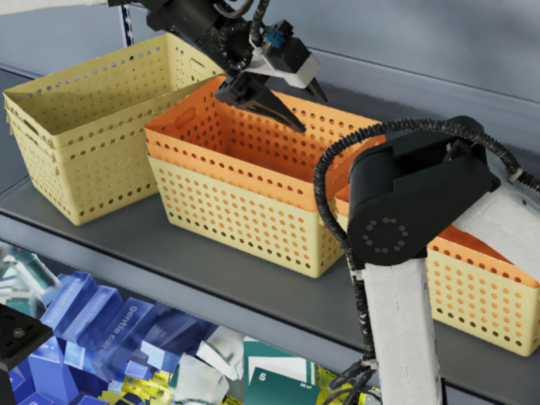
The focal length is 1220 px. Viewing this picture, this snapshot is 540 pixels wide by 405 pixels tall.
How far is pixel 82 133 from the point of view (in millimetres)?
1628

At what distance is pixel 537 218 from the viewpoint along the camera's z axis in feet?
3.250

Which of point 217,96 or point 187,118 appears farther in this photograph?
point 187,118

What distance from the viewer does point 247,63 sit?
1251 mm

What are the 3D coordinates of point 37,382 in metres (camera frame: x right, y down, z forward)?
(-0.394, 0.304, 2.056)

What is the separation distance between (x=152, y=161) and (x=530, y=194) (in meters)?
0.733

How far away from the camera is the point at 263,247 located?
159.2 cm

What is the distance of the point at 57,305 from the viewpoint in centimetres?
203.2

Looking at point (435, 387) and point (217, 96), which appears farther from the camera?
point (217, 96)

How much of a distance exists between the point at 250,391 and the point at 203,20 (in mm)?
818

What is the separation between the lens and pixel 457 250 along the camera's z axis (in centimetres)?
138.5

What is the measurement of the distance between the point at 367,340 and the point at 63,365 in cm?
103.5

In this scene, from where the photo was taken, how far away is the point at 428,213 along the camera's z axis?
38.16 inches

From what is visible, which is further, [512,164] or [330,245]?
[330,245]

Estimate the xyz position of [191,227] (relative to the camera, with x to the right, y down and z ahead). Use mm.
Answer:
(-107, 34, 1666)

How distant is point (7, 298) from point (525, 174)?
4.511ft

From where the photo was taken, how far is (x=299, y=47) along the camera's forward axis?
1226mm
